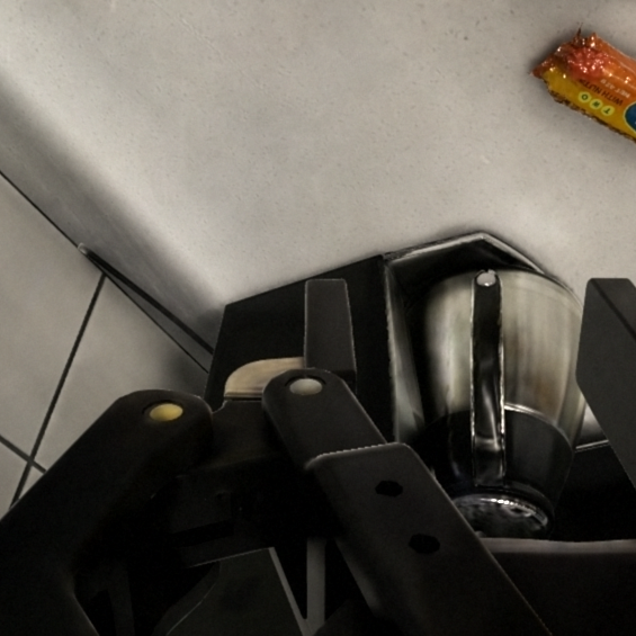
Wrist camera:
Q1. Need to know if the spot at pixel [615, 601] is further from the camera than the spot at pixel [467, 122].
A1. no

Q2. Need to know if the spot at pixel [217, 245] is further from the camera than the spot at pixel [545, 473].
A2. yes

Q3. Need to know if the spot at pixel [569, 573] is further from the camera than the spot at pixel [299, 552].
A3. no

